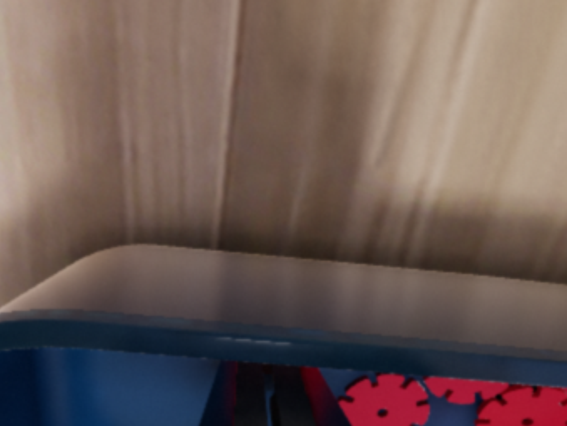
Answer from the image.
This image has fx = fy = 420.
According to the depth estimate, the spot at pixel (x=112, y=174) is 118 millimeters from the camera.
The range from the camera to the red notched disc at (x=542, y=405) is 141 millimeters.
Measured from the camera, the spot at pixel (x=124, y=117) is 115 millimeters away.
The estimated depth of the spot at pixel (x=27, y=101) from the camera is 111 millimeters.
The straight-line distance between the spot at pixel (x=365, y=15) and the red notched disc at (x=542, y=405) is 133 millimeters.
